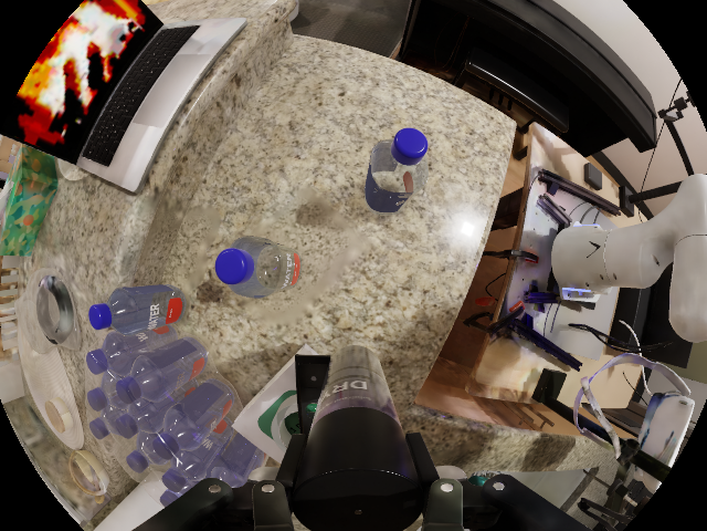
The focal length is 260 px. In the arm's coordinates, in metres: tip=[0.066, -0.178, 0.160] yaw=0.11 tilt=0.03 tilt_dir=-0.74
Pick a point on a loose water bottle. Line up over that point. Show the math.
Loose water bottle: at (270, 276)
Spot straight below the gripper: (352, 366)
Offset right in the image ≈ -0.077 m
Offset up in the image ≈ 0.085 m
Image right, in the arm's axes = (cos(yaw), sin(yaw)) = (cos(0.11), sin(0.11)) = (0.994, 0.110)
Image up, in the arm's axes = (-sin(yaw), cos(yaw)) = (-0.110, 0.994)
Move = offset right × image right + offset up × image up = -0.077 × (0.994, 0.110) + 0.085 × (-0.110, 0.994) = (-0.086, 0.076) m
New position = tip + move = (0.066, -0.178) + (-0.086, 0.076) = (-0.020, -0.102) m
Distance to move = √((-0.086)² + 0.076²) = 0.115 m
Lined up before moving (within 0.02 m)? 0.115 ≥ 0.02, so no
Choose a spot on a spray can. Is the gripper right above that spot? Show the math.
Spray can: at (356, 382)
Spot straight below the gripper: (352, 366)
Offset right in the image ≈ 0.001 m
Offset up in the image ≈ 0.023 m (measured in the arm's xy plane; from this camera angle, the point appears below the landing spot)
Image right, in the arm's axes = (cos(yaw), sin(yaw)) = (cos(0.11), sin(0.11)) = (0.994, 0.110)
Image up, in the arm's axes = (-sin(yaw), cos(yaw)) = (-0.110, 0.994)
Move = offset right × image right + offset up × image up = 0.001 × (0.994, 0.110) + 0.023 × (-0.110, 0.994) = (-0.002, 0.023) m
New position = tip + move = (0.066, -0.178) + (-0.002, 0.023) = (0.064, -0.155) m
Distance to move = √((-0.002)² + 0.023²) = 0.023 m
Lined up (within 0.02 m)? 0.023 ≥ 0.02, so no
